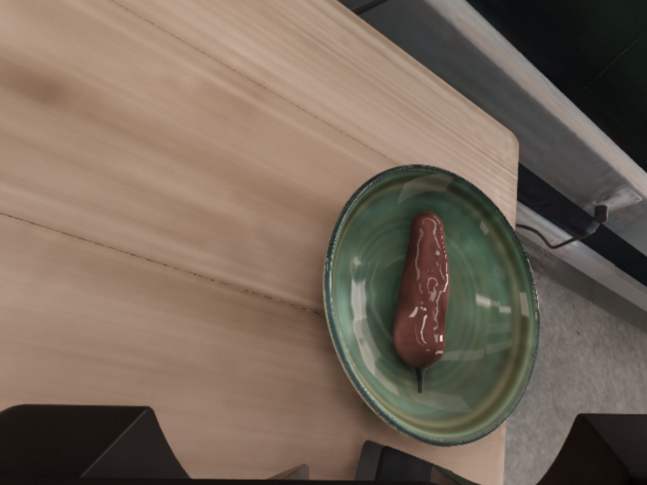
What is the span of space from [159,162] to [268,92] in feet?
0.336

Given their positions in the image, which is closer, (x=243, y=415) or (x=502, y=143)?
(x=243, y=415)

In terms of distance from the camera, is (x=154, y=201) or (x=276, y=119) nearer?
(x=154, y=201)

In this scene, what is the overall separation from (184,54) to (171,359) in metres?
0.209

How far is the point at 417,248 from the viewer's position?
261mm

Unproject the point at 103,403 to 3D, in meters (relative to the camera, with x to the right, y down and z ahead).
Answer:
(-0.107, 0.084, 0.200)

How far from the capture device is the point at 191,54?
0.280m

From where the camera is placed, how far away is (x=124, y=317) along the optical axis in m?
0.216

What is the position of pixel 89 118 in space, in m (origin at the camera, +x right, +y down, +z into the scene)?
(-0.131, -0.072, 0.243)

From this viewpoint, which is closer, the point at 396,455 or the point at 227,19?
the point at 396,455

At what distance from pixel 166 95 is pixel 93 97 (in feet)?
0.129

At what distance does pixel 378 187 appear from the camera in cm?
24.9

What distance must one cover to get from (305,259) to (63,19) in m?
0.205

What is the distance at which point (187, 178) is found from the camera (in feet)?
0.826

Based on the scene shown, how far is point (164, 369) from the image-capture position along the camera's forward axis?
21.3 cm

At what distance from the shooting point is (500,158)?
0.390 metres

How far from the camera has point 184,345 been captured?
0.723 feet
